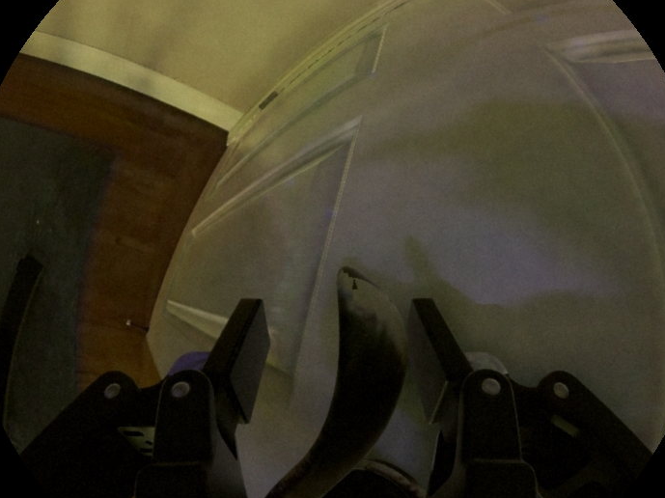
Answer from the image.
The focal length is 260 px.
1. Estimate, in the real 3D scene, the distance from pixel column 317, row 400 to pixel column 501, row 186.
Pixel column 317, row 400 and pixel column 501, row 186 sit about 5.5 inches from each other.
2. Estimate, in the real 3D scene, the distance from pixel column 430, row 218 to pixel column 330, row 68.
Pixel column 430, row 218 and pixel column 330, row 68 sit about 18.0 inches from each other.
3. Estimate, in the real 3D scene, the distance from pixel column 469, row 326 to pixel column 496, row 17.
Pixel column 469, row 326 and pixel column 496, row 17 sit about 11.7 inches from each other.
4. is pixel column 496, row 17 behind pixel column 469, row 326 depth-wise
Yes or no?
yes
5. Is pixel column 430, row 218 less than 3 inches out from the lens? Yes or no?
no
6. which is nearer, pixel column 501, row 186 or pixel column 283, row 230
Between pixel column 283, row 230 and pixel column 501, row 186, the nearer to the camera turns out to be pixel column 501, row 186.
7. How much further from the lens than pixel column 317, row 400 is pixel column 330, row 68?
The distance from the camera to pixel column 330, row 68 exceeds that to pixel column 317, row 400 by 11.9 inches.
